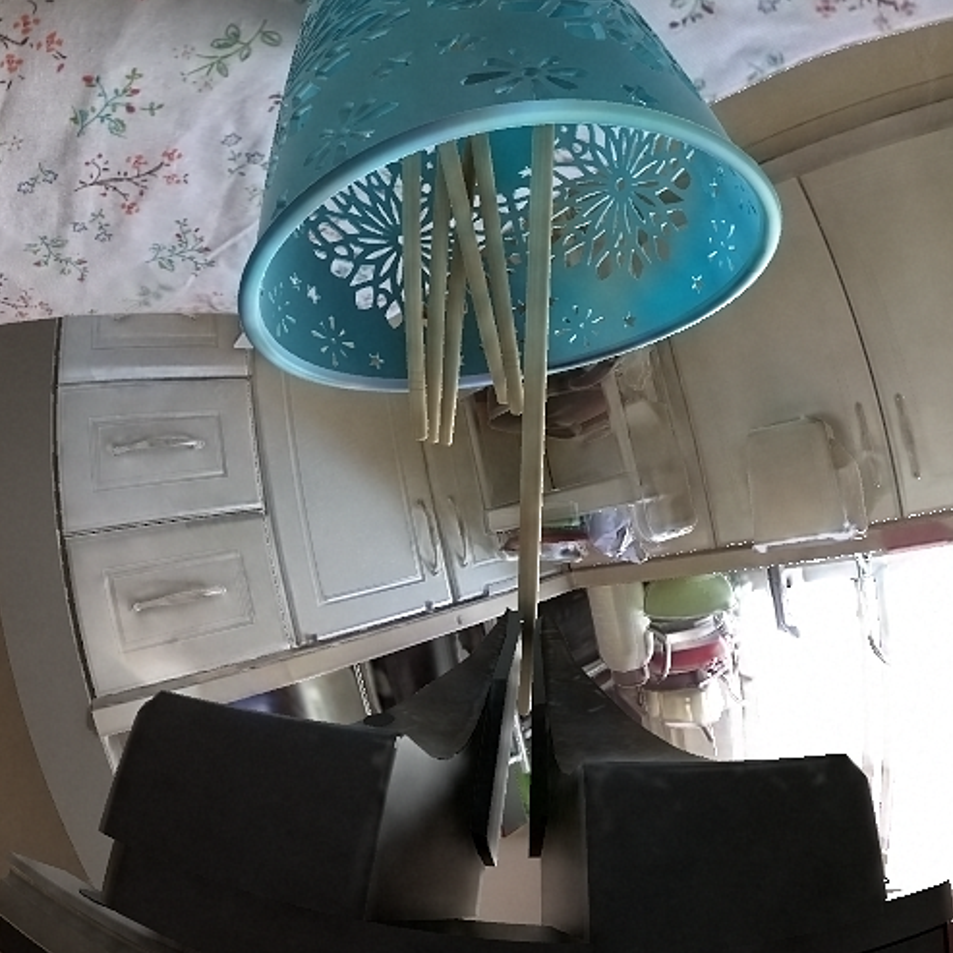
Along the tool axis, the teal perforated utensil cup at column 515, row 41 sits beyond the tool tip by 2 centimeters.
